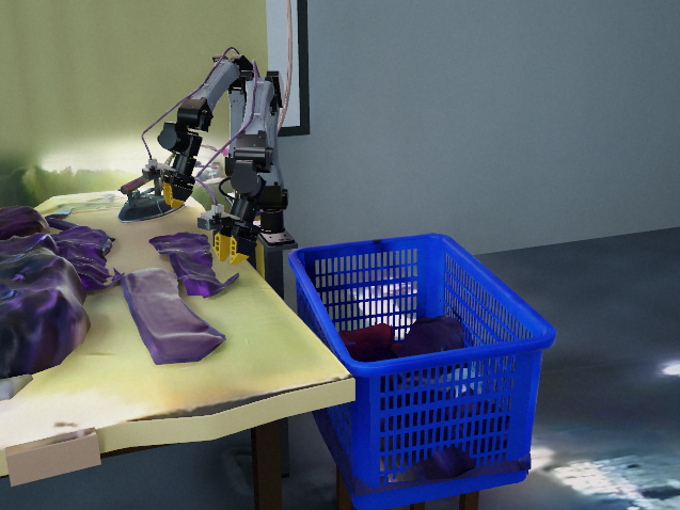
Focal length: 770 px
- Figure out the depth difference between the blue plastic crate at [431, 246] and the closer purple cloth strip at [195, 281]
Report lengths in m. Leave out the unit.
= 0.32
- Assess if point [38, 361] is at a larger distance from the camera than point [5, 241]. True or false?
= false
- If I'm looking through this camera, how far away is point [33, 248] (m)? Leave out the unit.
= 1.80
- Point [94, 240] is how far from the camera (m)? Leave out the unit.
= 2.02
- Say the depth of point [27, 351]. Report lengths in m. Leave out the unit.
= 1.38
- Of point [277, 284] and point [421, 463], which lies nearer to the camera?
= point [421, 463]
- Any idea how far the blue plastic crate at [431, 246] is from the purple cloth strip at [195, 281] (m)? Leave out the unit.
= 0.65
